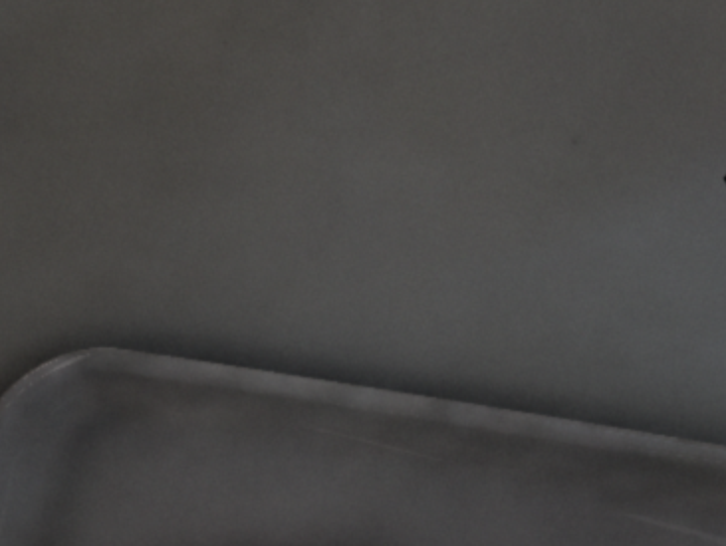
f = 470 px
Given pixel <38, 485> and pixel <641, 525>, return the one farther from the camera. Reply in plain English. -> In terms of distance to the camera, between pixel <38, 485> and pixel <641, 525> the larger belongs to pixel <641, 525>.
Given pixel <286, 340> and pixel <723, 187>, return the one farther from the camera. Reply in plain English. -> In terms of distance to the camera, between pixel <286, 340> and pixel <723, 187> the larger belongs to pixel <723, 187>.
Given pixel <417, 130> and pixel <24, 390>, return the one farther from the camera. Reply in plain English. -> In terms of distance to the camera, between pixel <417, 130> and pixel <24, 390> the larger belongs to pixel <417, 130>.
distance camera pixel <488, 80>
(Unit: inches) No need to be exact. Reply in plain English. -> Pixel <488, 80> is at a depth of 6 in.
